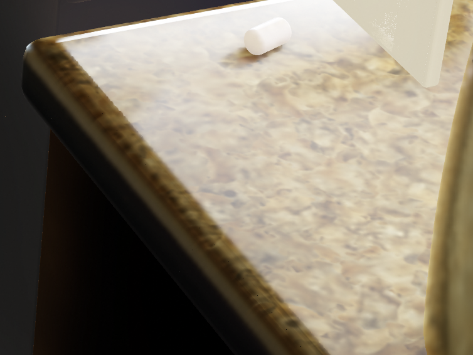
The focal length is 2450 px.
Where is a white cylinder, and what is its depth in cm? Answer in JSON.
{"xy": [271, 33], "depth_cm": 137.4}
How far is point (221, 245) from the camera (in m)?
1.220
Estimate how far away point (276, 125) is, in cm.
132.0
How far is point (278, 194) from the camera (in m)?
1.264
